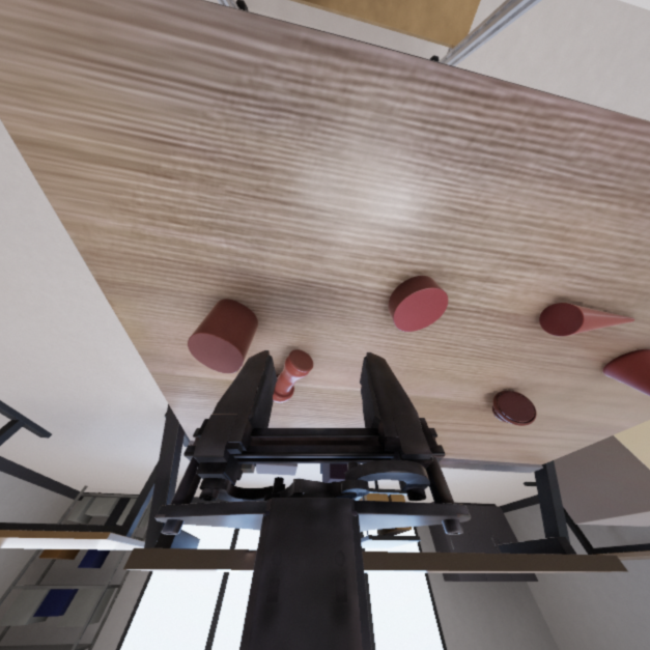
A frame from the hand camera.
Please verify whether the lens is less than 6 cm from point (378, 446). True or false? False.
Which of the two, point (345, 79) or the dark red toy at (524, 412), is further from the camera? The dark red toy at (524, 412).
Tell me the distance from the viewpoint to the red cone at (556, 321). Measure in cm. 15.2 cm.
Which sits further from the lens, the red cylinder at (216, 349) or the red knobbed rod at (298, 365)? The red knobbed rod.
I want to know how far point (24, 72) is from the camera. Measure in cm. 8.2 cm.
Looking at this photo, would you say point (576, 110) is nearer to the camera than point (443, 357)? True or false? True.
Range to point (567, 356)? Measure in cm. 19.3 cm.
